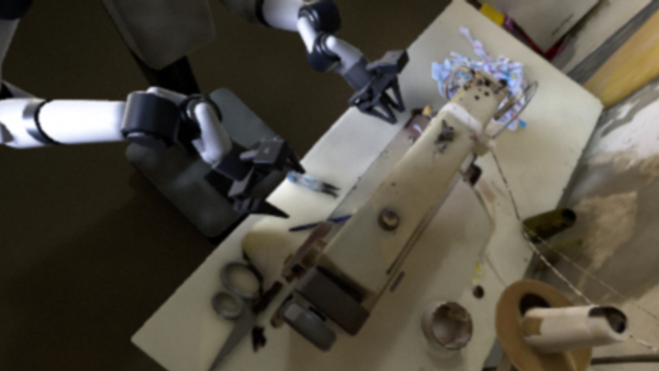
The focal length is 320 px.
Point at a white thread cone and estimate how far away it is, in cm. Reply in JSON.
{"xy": [584, 321], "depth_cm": 31.9}
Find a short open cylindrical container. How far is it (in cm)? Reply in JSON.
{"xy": [454, 336], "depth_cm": 62.3}
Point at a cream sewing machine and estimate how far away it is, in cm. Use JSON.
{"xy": [374, 234], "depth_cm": 42.2}
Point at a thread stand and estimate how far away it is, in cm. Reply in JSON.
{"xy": [511, 310], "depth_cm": 40.5}
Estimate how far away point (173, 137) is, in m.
0.45
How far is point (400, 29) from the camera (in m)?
1.94
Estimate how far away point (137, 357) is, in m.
1.15
